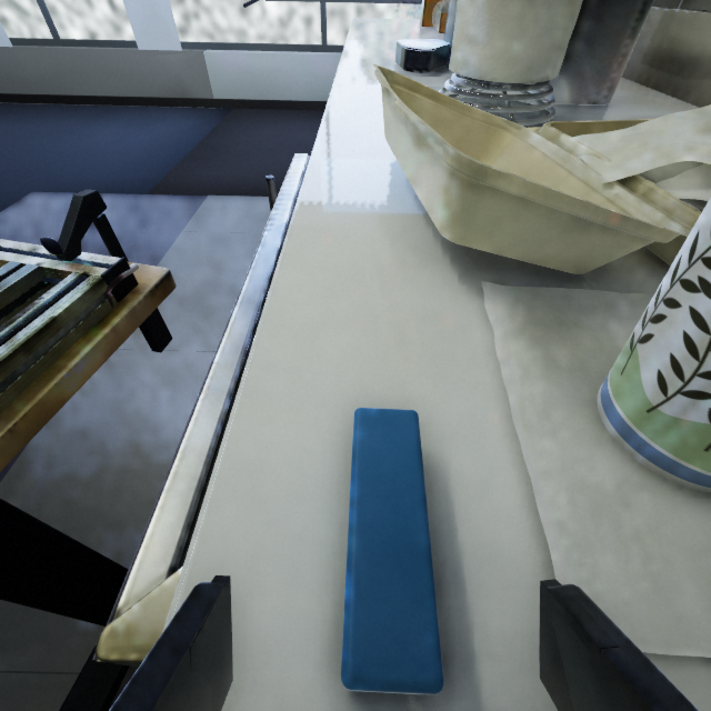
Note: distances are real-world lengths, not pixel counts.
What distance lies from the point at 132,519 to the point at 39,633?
0.855 feet

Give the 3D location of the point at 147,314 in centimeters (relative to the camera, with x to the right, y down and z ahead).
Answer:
(-25.5, -5.0, 43.8)

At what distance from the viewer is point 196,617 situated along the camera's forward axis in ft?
0.20

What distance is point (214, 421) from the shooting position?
213 millimetres

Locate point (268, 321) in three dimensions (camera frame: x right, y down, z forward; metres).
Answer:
(-0.049, -0.019, 0.201)

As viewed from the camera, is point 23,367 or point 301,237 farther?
point 23,367

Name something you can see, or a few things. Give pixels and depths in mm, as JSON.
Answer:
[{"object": "blue block", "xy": [398, 532], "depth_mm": 103}, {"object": "small black box", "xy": [419, 61], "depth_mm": 706}, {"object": "beige disposable food tray", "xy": [490, 189], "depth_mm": 168}]

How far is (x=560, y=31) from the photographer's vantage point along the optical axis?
0.42 meters

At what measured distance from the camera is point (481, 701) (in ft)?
0.32

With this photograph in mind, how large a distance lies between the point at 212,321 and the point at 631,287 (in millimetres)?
1484

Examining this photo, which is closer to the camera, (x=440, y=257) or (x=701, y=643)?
(x=701, y=643)

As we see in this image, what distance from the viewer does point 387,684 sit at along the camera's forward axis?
0.265 feet

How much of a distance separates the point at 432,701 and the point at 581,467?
9.5cm

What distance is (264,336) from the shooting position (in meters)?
0.19

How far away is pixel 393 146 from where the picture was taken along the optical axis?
0.29 m

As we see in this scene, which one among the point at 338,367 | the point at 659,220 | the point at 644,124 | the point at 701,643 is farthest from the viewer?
the point at 644,124

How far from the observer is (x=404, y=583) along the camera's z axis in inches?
3.70

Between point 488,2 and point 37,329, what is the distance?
0.59 meters
